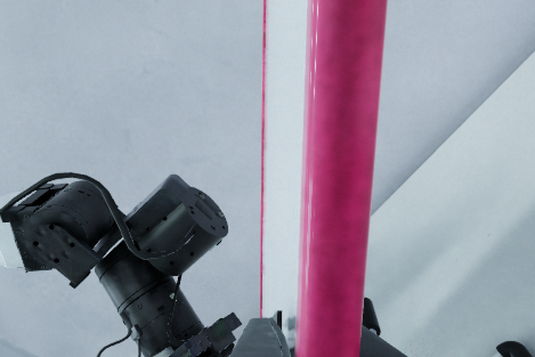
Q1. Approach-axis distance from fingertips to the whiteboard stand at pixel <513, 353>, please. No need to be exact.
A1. That'd be 17 cm.

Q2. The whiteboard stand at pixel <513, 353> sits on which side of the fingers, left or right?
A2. Going by the photo, right.

